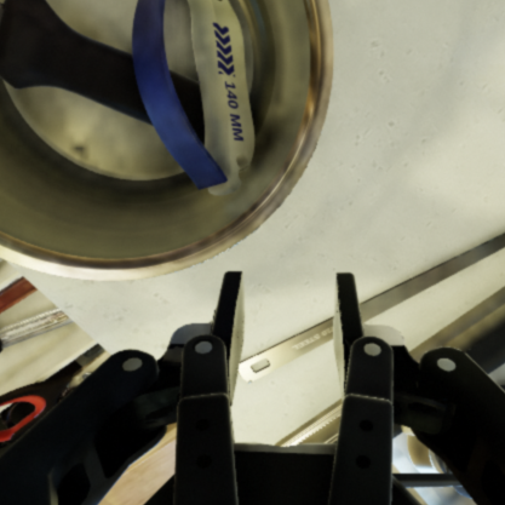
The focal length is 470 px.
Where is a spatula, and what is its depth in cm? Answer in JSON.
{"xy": [87, 64], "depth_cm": 19.8}
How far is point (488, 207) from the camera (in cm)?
34.7
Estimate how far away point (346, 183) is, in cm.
31.7
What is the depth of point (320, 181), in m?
0.313
